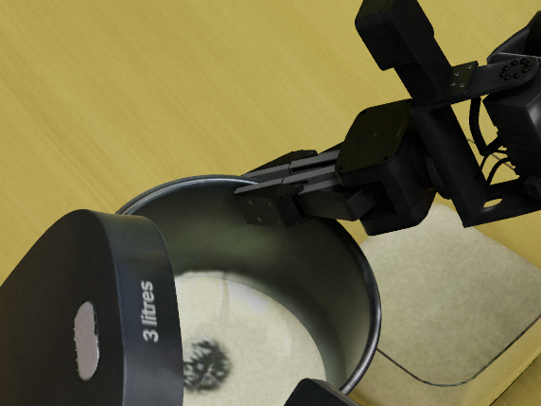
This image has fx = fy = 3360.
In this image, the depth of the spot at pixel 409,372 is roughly 2.45 metres.
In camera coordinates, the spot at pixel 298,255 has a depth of 2.36 metres.
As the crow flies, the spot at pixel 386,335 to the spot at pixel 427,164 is 0.34 metres.
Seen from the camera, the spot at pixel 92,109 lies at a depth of 2.69 metres.
